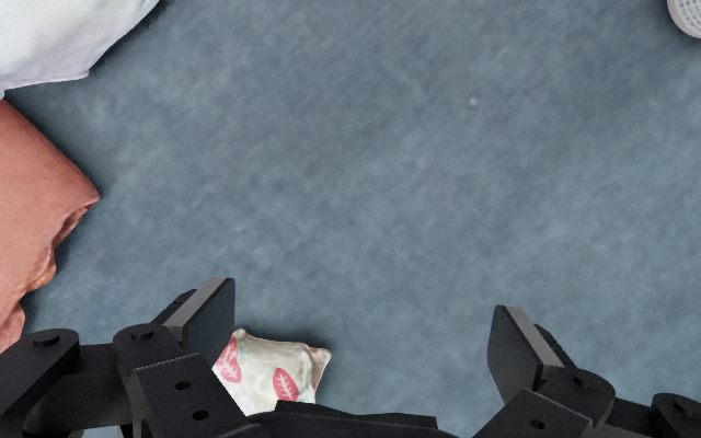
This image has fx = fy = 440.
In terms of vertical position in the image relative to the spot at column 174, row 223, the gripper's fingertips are further down.
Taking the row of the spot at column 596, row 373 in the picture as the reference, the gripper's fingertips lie above it.
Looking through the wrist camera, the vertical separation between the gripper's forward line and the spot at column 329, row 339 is 0.07 metres down.
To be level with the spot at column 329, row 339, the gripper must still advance 0.10 metres.
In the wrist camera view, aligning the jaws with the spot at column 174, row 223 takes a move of 0.11 metres left and 0.00 metres up.
